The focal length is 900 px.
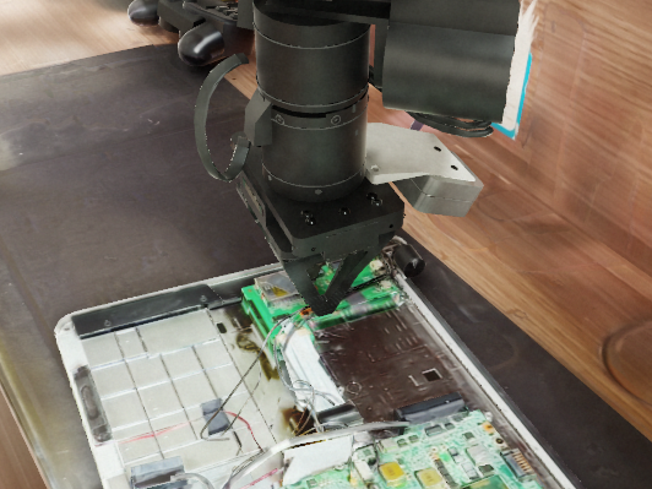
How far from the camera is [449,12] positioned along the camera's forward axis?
1.331 feet

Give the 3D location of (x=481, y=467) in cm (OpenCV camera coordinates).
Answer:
(8.0, 11.5, 46.6)

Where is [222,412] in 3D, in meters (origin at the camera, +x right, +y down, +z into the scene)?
(-0.057, 0.093, 0.504)

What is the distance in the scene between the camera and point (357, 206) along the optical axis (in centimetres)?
47.8

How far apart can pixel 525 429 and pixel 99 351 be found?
9.91 inches

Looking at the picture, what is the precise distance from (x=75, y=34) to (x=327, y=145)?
0.585m

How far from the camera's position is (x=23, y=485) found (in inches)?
55.51

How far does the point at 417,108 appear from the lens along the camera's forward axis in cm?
43.3

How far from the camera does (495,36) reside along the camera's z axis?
40.6cm

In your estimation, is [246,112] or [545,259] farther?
[545,259]

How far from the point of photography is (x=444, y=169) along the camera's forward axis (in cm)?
51.3

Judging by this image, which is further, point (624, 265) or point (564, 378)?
point (624, 265)

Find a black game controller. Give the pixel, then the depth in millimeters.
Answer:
(211, 41), 871 millimeters

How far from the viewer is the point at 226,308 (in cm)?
57.8

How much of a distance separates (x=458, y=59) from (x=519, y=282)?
26.2 centimetres

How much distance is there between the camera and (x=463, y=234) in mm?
679

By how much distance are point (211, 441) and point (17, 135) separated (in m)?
0.397

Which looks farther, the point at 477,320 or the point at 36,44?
the point at 36,44
